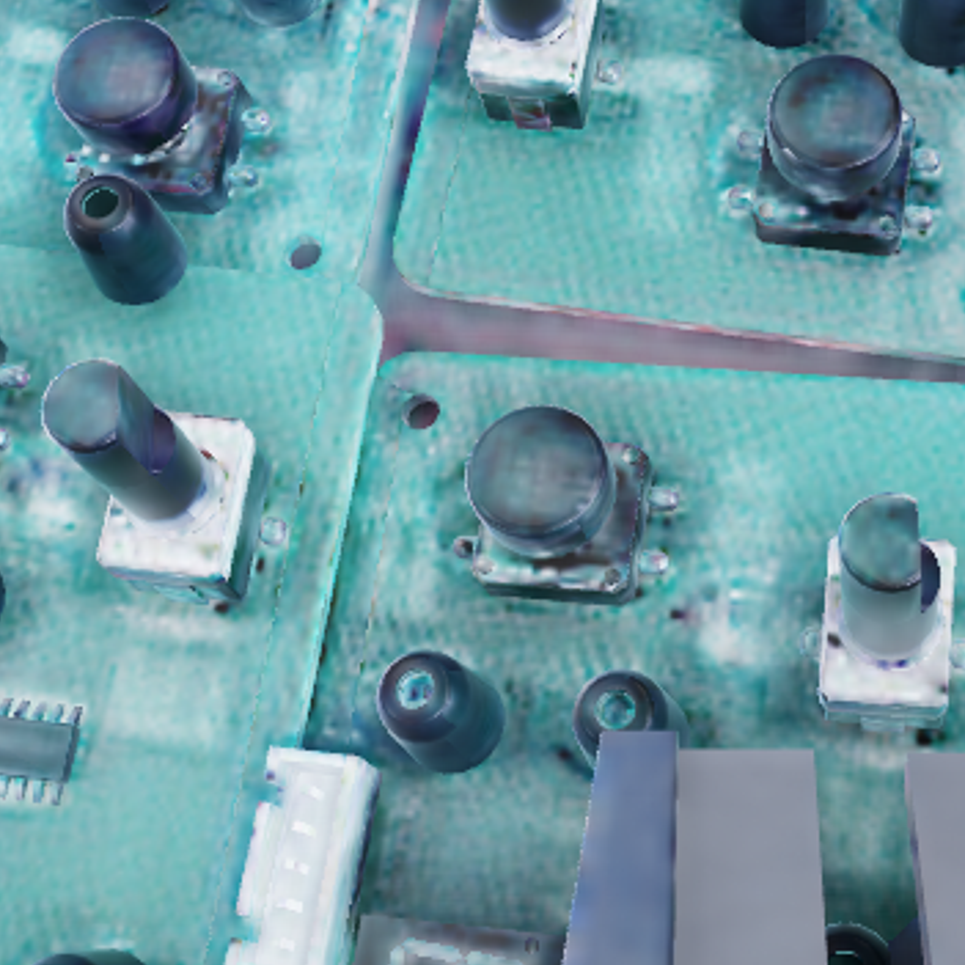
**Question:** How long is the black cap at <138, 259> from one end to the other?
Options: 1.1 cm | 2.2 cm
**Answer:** 1.1 cm

